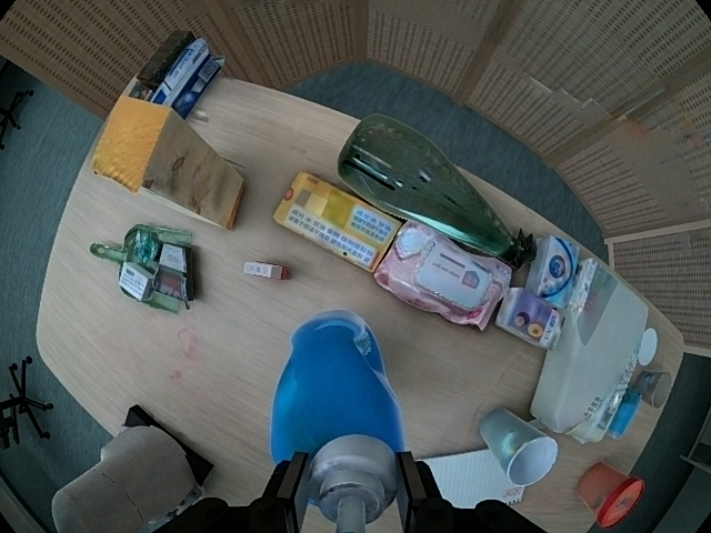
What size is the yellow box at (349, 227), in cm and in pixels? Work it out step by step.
True size ≈ 14.6 cm
Edges: (286, 193), (387, 248)
Size in the image = √((387 - 286)² + (248 - 193)²) = 115 px
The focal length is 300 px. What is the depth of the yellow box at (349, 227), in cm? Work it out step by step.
Distance = focal length · true size / size in the image = 300 · 14.6 / 115 = 38.1 cm
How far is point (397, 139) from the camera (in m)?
0.290
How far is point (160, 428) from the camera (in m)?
0.368
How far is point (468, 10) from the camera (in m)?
0.657
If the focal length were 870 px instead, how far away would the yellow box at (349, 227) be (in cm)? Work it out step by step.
Distance = focal length · true size / size in the image = 870 · 14.6 / 115 = 110.5 cm
